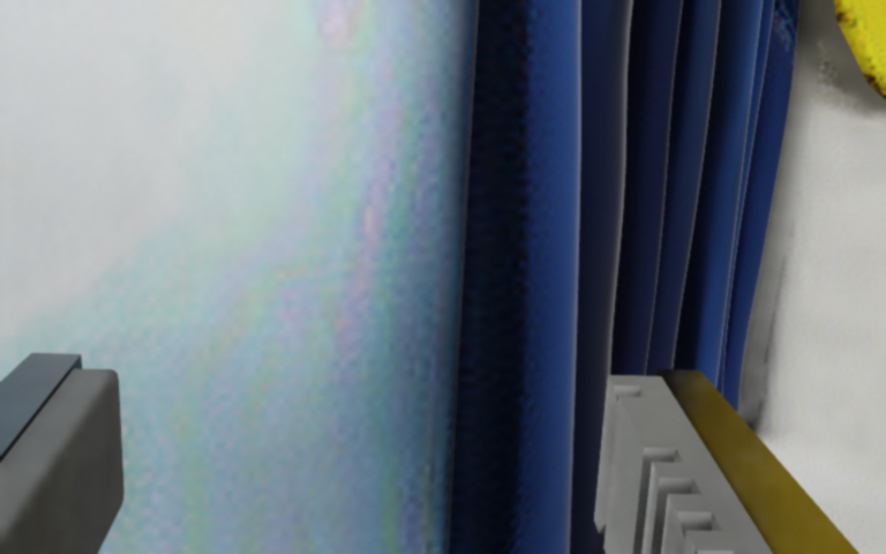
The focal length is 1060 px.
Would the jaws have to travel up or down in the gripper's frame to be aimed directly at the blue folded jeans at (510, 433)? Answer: Down
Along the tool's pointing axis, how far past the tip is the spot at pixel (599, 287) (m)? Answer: 0.101 meters
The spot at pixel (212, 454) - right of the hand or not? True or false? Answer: False
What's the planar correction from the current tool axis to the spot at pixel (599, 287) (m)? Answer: Right: 0.037 meters; down: 0.020 meters
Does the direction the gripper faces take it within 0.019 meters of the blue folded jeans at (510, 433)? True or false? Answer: False
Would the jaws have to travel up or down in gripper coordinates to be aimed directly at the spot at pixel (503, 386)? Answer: Down
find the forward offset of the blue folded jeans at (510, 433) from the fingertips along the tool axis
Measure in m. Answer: 0.060 meters
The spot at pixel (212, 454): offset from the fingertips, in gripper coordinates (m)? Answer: Left: 0.021 meters; down: 0.025 meters; forward: 0.049 meters
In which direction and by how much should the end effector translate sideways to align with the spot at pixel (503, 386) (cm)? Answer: Right: 1.6 centimeters
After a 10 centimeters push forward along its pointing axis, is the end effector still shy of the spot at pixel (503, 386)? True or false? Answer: False
